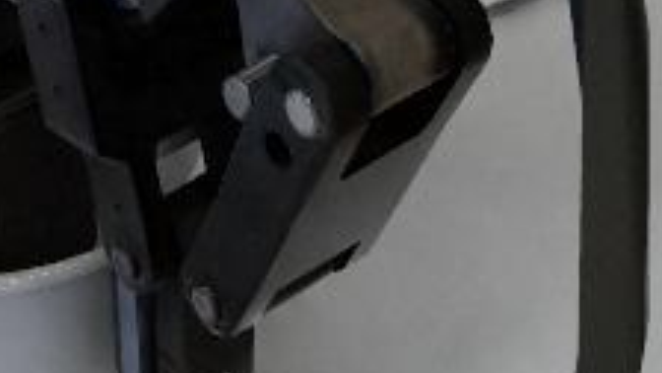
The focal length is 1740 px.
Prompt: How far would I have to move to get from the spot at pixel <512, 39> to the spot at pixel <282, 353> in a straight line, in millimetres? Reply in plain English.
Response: The actual distance between the spot at pixel <512, 39> and the spot at pixel <282, 353> is close to 134 millimetres.

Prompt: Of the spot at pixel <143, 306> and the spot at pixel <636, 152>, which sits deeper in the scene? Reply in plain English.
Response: Between the spot at pixel <143, 306> and the spot at pixel <636, 152>, the more distant from the lens is the spot at pixel <143, 306>.

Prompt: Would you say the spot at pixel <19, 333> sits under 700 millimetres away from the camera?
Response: Yep

